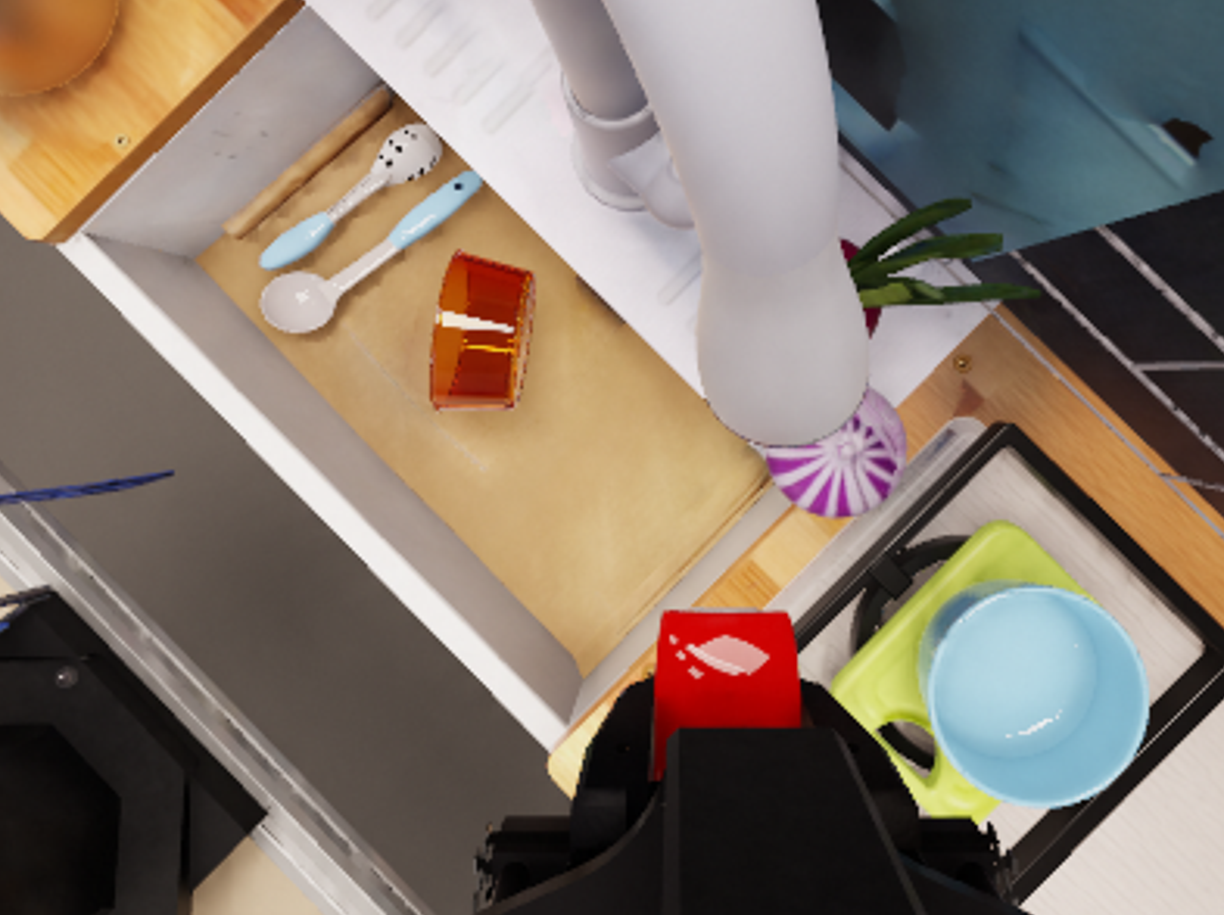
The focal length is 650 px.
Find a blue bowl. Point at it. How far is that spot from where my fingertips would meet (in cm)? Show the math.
Where the fingertips would meet: at (723, 722), depth ~ 17.2 cm
Blue bowl: at (1048, 729), depth ~ 25.3 cm
Forward = object depth - fingertip depth = 25.3 - 17.2 = 8.1 cm
Right of the fingertips ~ 13.3 cm
Down from the fingertips ~ 4.8 cm
Straight-line distance = sqrt(forward**2 + right**2 + down**2) = sqrt(8.1**2 + 13.3**2 + 4.8**2) = 16.3 cm
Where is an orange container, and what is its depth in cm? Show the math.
Position in the image: (478, 297)
Opposite edges: (472, 410), (491, 258)
Apparent size = sqrt((491 - 472)**2 + (410 - 258)**2) = 153 px
True size ~ 7.5 cm
Distance = focal length * true size / apparent size = 650 * 7.5 / 153 = 31.9 cm
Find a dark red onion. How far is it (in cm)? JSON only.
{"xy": [870, 284], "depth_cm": 21.3}
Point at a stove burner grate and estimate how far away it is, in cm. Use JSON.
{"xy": [1032, 854], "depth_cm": 26.8}
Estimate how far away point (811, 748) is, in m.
0.098
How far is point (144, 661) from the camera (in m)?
0.289
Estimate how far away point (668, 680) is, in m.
0.159
